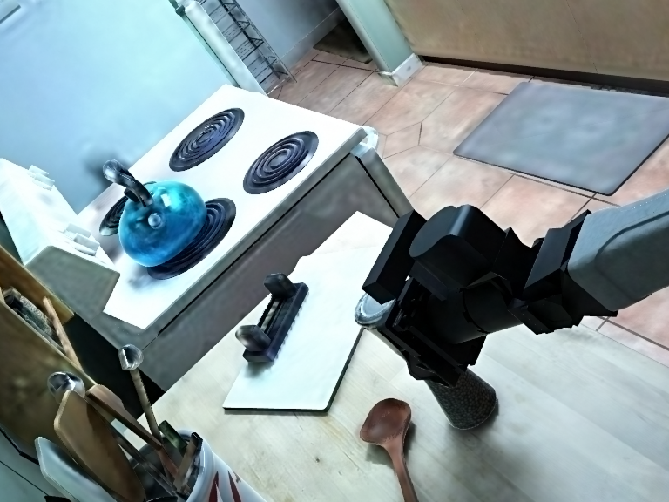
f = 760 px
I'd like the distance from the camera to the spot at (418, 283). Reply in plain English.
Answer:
Along the camera's viewing axis, the spot at (418, 283) is 0.742 m out.
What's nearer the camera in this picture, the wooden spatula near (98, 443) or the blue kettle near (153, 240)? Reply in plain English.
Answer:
Of the wooden spatula near (98, 443) and the blue kettle near (153, 240), the camera is closer to the wooden spatula.
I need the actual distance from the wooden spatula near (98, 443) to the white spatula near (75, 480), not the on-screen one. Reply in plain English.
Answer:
Going straight from the wooden spatula near (98, 443) to the white spatula near (75, 480) covers 0.062 m.
